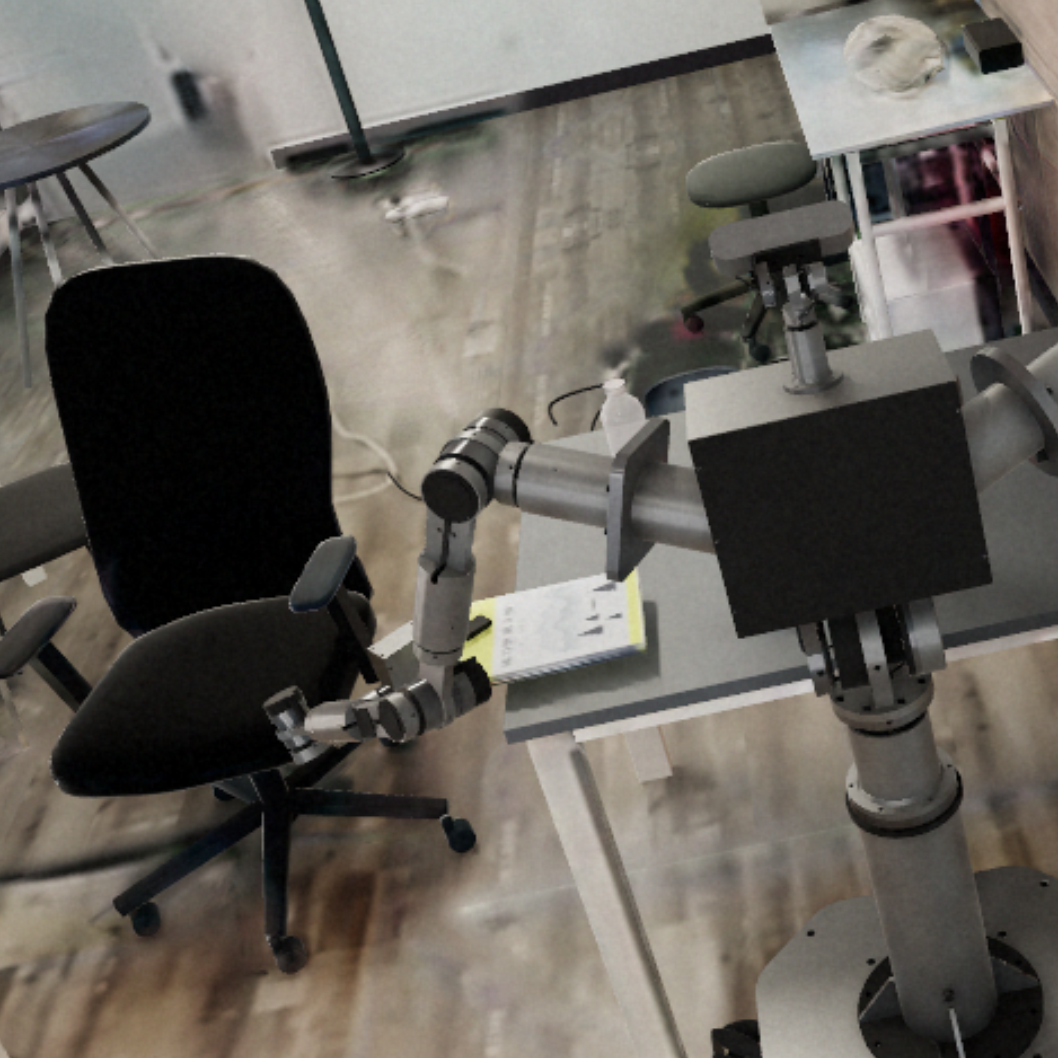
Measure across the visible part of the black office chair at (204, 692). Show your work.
Actual span ≈ 133.5 cm
Endpoints: (68, 277), (296, 971)
Span in the image = sqrt((296 - 68)^2 + (971 - 277)^2) = 730 px
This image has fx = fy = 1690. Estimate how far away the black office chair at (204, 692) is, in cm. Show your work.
Distance = focal length * actual span / span in the image = 1690 * 133.5 / 730 = 309.1 cm
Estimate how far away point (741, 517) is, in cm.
180.1
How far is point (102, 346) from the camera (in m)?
3.135
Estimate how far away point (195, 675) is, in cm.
304.2
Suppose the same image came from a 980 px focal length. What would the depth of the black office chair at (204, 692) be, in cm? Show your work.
Distance = focal length * actual span / span in the image = 980 * 133.5 / 730 = 179.2 cm
